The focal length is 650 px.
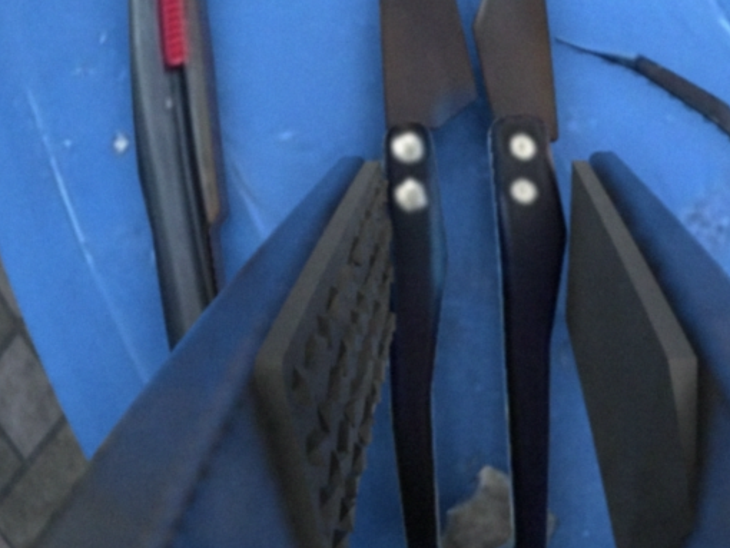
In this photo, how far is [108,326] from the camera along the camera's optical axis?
0.122 m

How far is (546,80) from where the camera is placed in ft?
0.300

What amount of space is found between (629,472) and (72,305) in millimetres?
112

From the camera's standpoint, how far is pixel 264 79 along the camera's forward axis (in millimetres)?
115

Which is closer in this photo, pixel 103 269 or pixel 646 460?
pixel 646 460

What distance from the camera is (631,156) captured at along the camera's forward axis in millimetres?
103

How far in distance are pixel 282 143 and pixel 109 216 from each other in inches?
1.50

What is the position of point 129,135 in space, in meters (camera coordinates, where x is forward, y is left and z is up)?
(0.121, 0.047, 0.027)

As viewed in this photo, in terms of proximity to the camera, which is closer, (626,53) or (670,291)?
(670,291)

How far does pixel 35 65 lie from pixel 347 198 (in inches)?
3.81

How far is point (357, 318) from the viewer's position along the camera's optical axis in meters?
0.064

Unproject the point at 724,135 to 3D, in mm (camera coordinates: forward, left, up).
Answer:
(100, -63, 26)

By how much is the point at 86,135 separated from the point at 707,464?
0.408ft

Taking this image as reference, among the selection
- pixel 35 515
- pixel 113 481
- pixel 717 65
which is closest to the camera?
pixel 113 481

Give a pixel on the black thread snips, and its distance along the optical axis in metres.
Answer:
(417, 100), 0.091 metres

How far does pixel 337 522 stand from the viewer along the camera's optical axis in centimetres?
5.5

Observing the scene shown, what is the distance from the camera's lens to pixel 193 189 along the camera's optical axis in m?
0.111

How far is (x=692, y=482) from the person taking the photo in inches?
1.45
